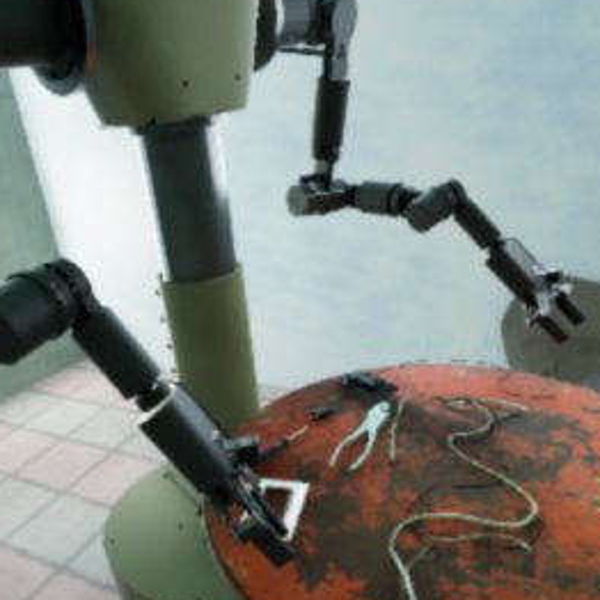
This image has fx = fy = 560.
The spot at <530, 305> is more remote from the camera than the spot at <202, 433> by 21.4 inches.
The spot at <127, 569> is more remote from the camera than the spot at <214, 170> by 6.5 inches.
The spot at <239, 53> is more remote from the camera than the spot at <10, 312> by 19.4 inches.
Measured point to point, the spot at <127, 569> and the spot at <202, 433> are 31.4 inches apart.
